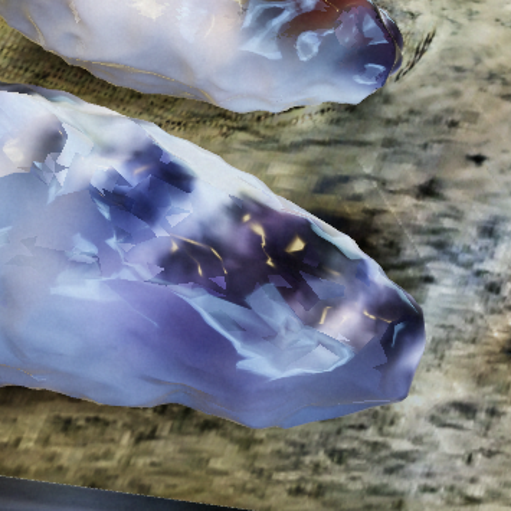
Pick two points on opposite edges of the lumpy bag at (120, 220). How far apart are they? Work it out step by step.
Actual size ≈ 10.8 cm
Edges: (59, 392), (155, 124)
Size in pixels = sqrt((155 - 59)^2 + (392 - 124)^2) = 285 px
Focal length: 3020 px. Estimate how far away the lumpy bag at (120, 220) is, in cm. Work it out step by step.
Depth = focal length * actual size / size in pixels = 3020 * 10.8 / 285 = 114.4 cm
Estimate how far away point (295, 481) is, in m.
1.114
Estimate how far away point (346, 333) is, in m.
1.114
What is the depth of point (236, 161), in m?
1.304
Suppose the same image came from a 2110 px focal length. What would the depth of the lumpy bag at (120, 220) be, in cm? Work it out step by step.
Depth = focal length * actual size / size in pixels = 2110 * 10.8 / 285 = 80.0 cm
